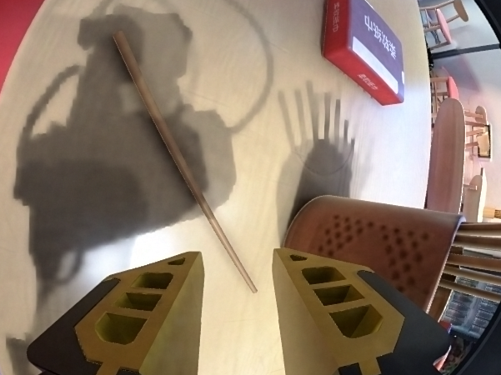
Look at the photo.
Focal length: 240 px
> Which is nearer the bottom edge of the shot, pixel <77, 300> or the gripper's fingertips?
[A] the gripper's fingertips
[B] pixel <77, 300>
B
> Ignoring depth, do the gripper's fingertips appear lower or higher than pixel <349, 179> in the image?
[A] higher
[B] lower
B
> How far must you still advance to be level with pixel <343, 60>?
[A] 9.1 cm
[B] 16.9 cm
B
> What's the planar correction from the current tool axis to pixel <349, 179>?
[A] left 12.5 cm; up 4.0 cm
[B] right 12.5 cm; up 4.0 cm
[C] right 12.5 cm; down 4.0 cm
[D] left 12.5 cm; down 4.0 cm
C
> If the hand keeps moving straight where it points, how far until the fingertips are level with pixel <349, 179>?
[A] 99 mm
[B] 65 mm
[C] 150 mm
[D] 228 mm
C
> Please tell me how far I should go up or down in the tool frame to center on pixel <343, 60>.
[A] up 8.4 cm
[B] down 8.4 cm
A
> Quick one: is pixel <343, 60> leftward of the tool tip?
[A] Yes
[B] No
B
